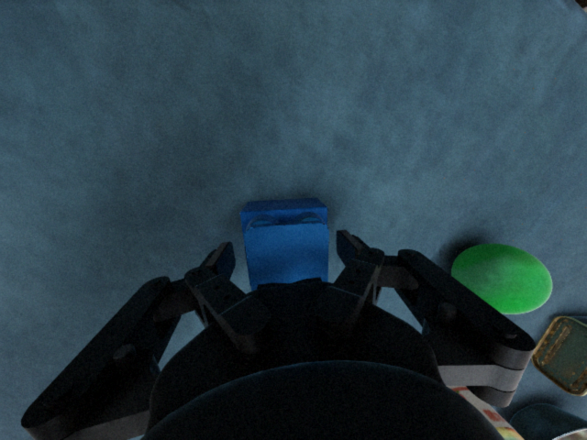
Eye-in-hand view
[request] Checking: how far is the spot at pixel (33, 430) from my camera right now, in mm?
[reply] 41
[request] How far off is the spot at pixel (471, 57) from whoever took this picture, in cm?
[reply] 14.1
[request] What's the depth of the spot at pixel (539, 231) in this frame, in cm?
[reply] 19.6
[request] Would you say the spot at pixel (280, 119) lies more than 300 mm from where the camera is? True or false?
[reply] false
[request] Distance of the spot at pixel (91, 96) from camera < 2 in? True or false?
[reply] false
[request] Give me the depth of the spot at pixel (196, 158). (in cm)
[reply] 14.7
